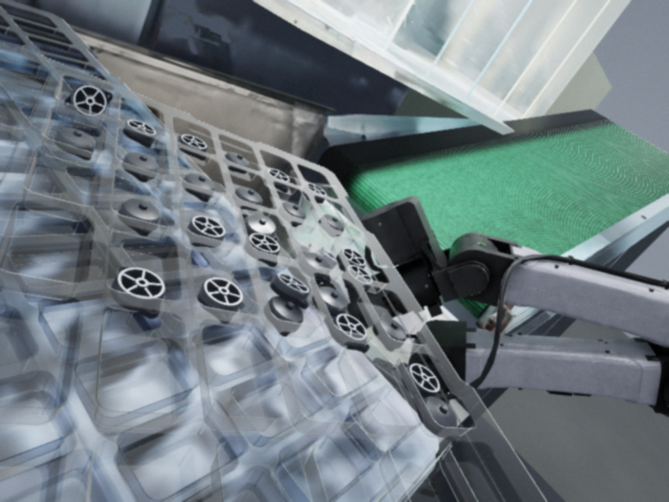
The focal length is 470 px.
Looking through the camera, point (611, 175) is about 1235 millimeters away.
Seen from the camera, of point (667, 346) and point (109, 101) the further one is point (667, 346).
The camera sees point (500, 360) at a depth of 531 millimeters.
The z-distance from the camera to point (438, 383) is 232 millimeters.
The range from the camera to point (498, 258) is 489 millimeters.
